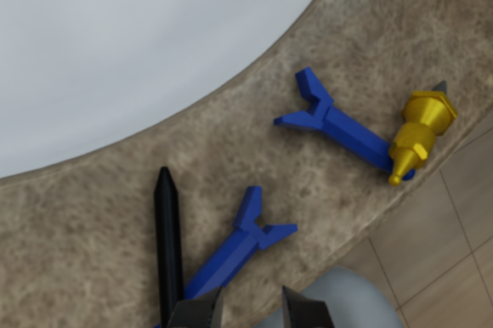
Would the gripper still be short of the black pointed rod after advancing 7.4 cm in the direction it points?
No
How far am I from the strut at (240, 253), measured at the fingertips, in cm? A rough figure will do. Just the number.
5
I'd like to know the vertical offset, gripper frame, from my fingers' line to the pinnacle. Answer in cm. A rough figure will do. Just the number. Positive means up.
8
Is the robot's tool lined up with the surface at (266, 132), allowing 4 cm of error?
No
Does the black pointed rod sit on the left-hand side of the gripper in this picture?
Yes
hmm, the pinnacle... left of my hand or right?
right
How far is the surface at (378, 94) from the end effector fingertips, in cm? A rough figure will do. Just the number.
17
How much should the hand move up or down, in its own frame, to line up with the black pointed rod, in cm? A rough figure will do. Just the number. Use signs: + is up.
2
